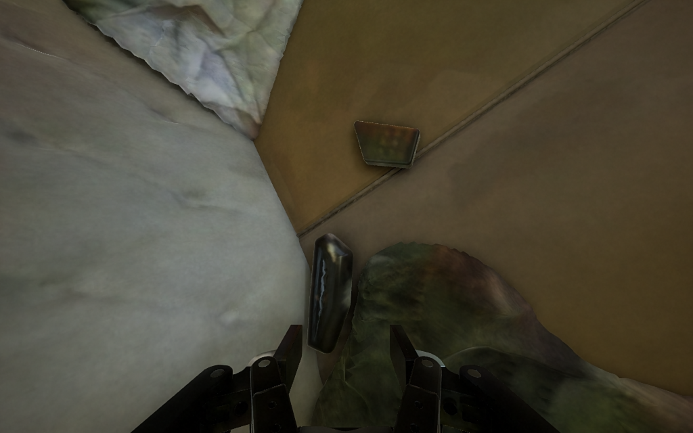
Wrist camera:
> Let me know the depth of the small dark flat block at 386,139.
It's about 26.1 centimeters away.
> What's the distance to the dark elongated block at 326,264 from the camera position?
I'd say 24.4 centimeters.
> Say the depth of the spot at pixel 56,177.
19.3 centimeters.
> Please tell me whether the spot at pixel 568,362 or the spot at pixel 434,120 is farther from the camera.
The spot at pixel 434,120, I'd say.
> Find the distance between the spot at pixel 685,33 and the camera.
I'd say 18.1 centimeters.
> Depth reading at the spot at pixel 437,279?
22.6 centimeters.
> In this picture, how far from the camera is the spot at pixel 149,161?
25.7 centimeters from the camera.
